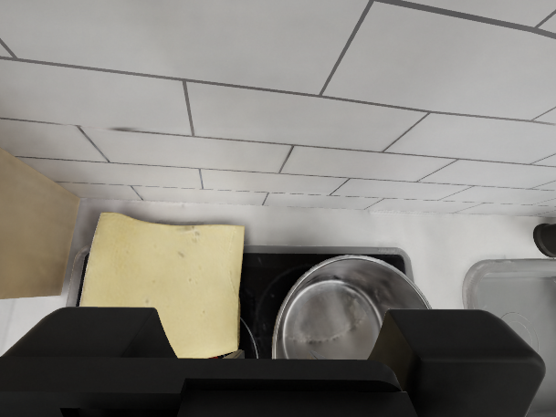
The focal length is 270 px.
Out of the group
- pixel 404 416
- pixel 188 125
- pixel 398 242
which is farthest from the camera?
pixel 398 242

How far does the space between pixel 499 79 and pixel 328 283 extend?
176 millimetres

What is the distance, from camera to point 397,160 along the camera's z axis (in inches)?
6.19

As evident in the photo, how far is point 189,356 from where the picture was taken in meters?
0.188

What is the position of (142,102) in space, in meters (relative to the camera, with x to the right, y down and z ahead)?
(-0.052, -0.041, 0.103)

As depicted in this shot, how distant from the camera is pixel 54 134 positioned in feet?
0.404

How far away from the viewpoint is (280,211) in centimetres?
24.4

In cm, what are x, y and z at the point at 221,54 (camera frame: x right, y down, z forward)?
(-1.7, -4.8, 8.2)

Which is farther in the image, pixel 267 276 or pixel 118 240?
pixel 267 276

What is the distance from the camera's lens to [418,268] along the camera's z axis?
0.257 m

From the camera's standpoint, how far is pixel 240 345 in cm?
20.4

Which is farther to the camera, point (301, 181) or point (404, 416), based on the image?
point (301, 181)

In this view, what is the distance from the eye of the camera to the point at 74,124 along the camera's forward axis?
116 mm

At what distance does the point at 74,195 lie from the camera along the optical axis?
0.666 feet

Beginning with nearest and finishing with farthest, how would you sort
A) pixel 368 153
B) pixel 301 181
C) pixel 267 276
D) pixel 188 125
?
pixel 188 125, pixel 368 153, pixel 301 181, pixel 267 276

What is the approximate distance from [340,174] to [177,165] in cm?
10.2

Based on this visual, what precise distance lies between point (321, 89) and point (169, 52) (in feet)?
0.171

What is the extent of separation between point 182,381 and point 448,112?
13.1 cm

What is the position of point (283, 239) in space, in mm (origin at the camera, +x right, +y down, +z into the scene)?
(5, 27, 237)

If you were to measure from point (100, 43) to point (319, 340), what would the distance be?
0.730 ft

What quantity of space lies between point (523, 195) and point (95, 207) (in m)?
0.351

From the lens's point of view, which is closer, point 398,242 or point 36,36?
point 36,36

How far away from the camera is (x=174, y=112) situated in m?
0.109
